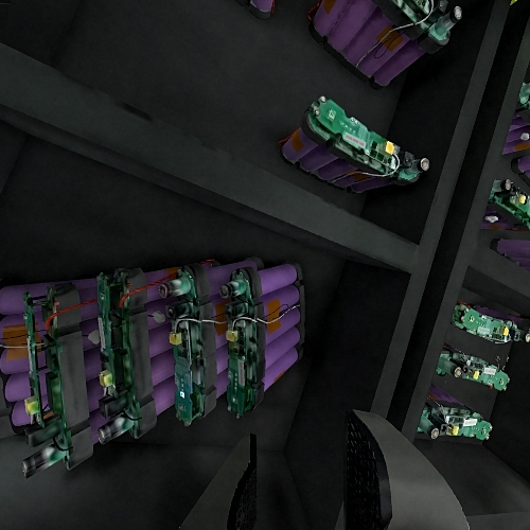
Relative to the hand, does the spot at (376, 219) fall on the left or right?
Right

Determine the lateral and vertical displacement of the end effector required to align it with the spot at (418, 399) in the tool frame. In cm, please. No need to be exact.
11 cm right, then 6 cm down

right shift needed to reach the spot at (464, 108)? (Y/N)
Y

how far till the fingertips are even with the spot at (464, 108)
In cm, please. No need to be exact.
12 cm

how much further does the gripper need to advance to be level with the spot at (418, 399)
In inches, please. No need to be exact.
4 in

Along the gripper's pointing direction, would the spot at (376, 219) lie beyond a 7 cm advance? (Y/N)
Y

